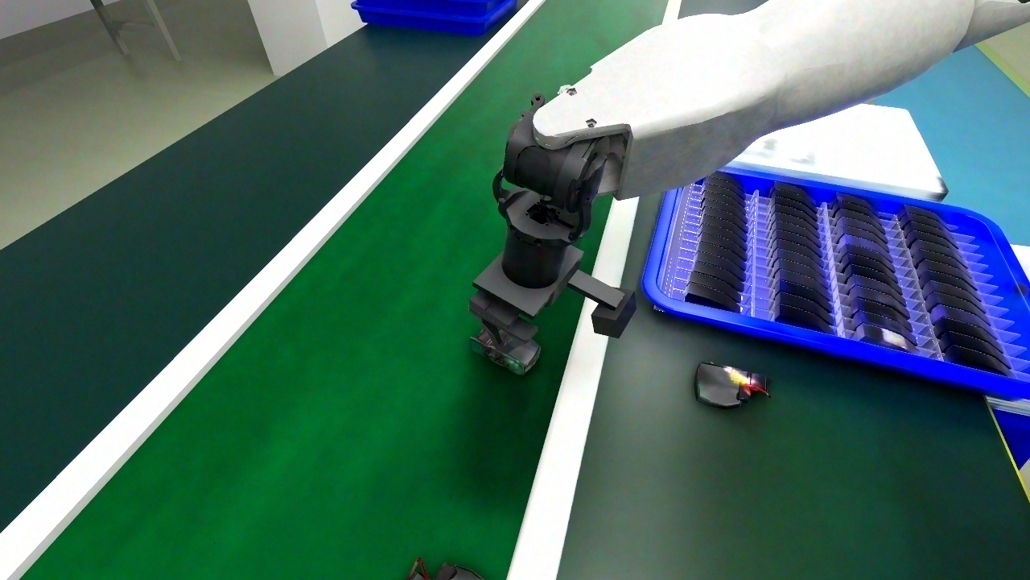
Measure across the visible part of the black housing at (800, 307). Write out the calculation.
Physical span ≈ 6.4 cm
Edge pixels: (775, 301), (829, 314)
Span in the image = √((829 - 775)² + (314 - 301)²) = 56 px
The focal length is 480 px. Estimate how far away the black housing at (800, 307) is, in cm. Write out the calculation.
Distance from the camera = focal length × physical span / span in the image = 480 × 6.4 / 56 = 54.9 cm
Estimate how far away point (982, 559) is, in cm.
40.7
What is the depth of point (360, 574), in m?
0.404
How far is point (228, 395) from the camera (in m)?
0.528
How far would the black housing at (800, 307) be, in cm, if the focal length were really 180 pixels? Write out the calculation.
Distance from the camera = focal length × physical span / span in the image = 180 × 6.4 / 56 = 20.6 cm
